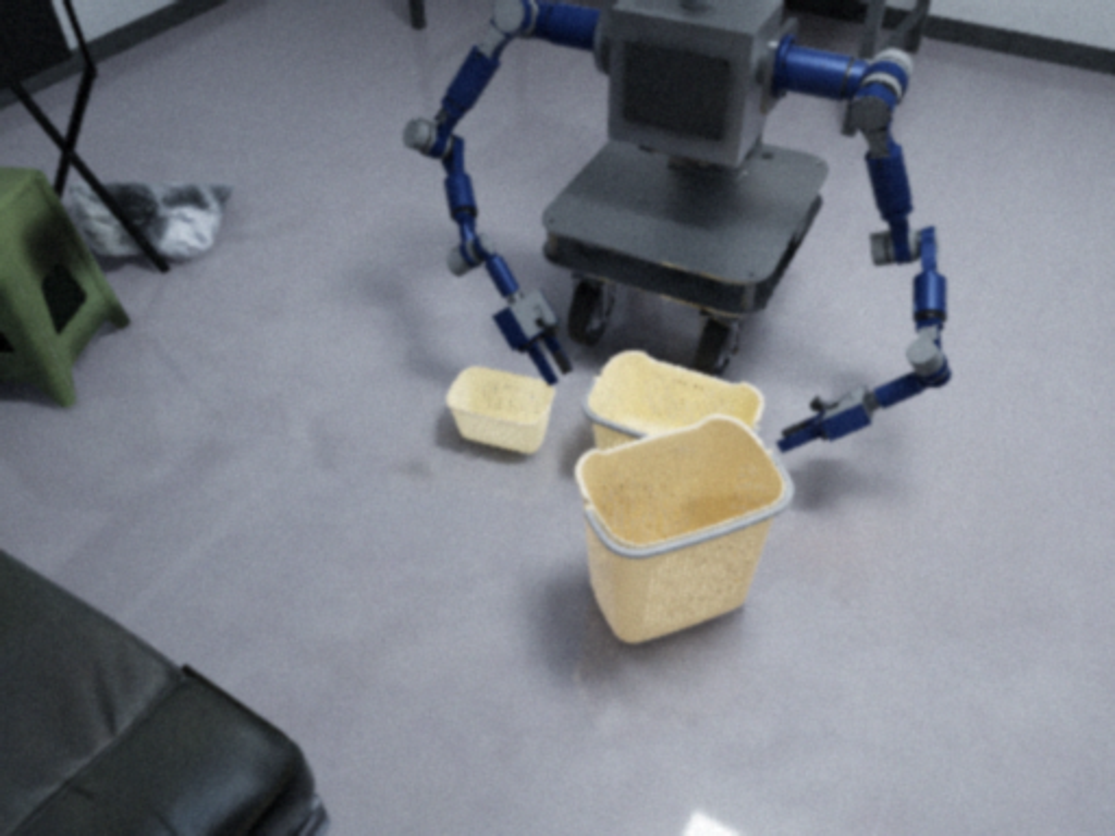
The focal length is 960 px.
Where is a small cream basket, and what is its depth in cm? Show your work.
Location: (530, 427)
Edge pixels: (446, 394), (548, 420)
Size in the image = sqrt((548 - 446)^2 + (420 - 394)^2) = 105 px
Physical size: about 22.6 cm
Depth = focal length * physical size / size in the image = 960 * 22.6 / 105 = 206.6 cm
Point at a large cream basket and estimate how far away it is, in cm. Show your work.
Location: (639, 599)
Edge pixels: (588, 553), (792, 494)
Size in the image = sqrt((792 - 588)^2 + (553 - 494)^2) = 212 px
Physical size: about 36.4 cm
Depth = focal length * physical size / size in the image = 960 * 36.4 / 212 = 164.8 cm
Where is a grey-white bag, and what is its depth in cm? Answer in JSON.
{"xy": [175, 212], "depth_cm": 261.3}
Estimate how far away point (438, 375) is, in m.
2.260
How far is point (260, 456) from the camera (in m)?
2.082
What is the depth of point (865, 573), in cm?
183.9
